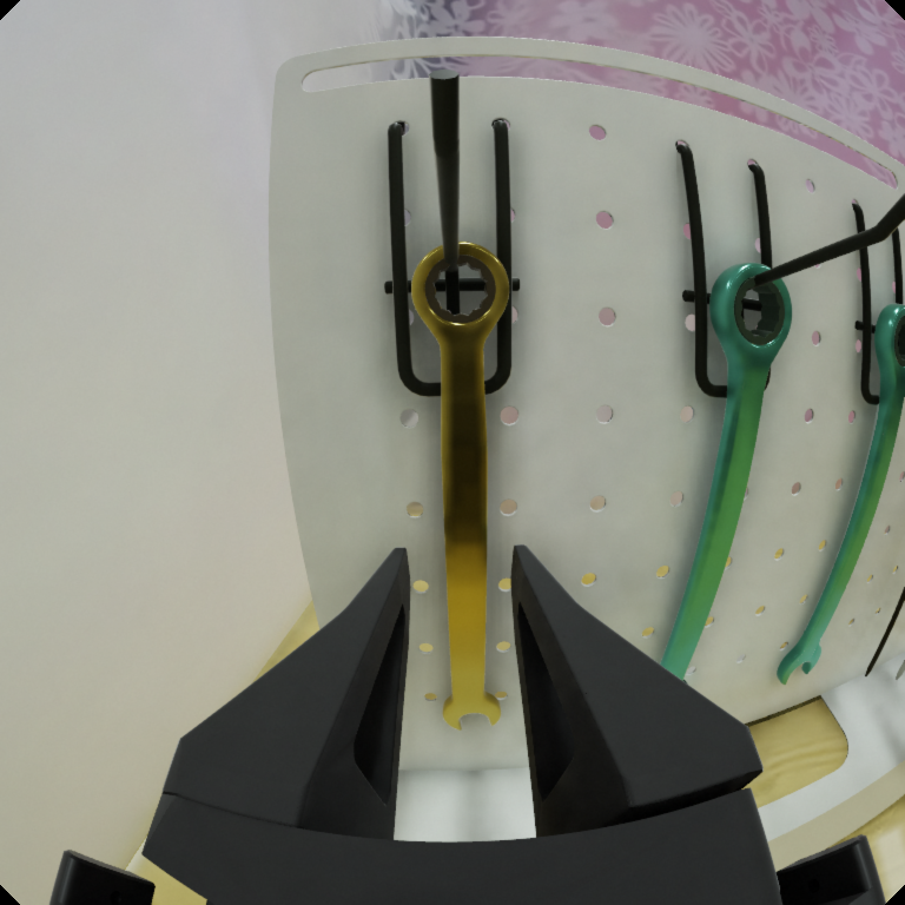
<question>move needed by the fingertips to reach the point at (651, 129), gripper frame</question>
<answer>right: 5.2 centimetres / up: 11.4 centimetres / forward: 3.8 centimetres</answer>
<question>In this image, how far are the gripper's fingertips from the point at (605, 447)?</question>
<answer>about 5.0 centimetres</answer>
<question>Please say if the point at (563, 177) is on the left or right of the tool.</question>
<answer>right</answer>
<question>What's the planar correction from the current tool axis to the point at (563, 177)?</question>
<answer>right: 2.6 centimetres / up: 9.5 centimetres</answer>
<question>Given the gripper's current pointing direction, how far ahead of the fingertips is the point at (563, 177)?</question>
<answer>about 3.4 centimetres</answer>
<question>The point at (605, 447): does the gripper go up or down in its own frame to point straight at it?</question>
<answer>up</answer>
